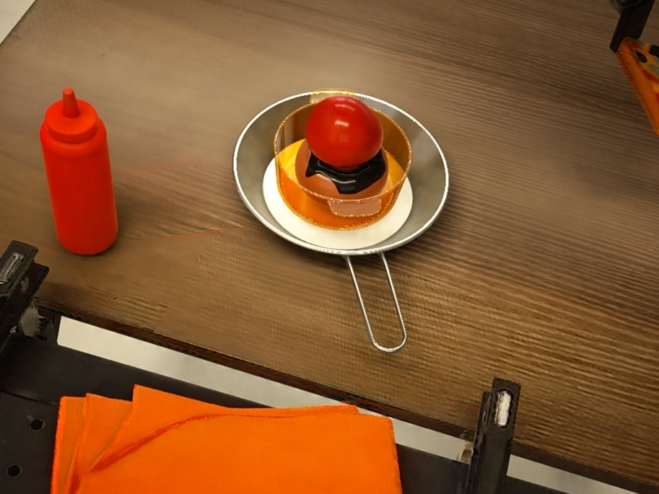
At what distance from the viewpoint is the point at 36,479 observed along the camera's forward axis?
453 millimetres

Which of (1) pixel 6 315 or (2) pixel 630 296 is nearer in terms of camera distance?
(1) pixel 6 315

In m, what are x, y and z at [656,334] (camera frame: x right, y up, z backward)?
(0.197, -0.053, -0.563)

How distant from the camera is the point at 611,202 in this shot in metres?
0.62

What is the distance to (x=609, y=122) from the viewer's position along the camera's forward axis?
0.67 m

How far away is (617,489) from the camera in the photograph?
1268 millimetres

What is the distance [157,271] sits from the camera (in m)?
0.55

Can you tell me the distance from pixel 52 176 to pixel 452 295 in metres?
0.24

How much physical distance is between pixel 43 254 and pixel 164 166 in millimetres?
98

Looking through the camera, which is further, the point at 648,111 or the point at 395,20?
the point at 395,20

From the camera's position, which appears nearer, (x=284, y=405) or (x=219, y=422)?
(x=219, y=422)

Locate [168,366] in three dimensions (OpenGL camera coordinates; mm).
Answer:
(-225, -168, -1312)

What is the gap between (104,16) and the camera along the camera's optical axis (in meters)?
0.69

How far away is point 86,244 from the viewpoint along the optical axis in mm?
545

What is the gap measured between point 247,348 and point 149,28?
279 mm

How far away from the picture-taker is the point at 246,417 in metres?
0.48

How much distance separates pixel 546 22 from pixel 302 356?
0.37 metres

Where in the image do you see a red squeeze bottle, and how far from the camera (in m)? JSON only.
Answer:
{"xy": [94, 200], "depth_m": 0.521}

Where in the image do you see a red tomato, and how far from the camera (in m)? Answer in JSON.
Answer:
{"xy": [350, 137], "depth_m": 0.544}
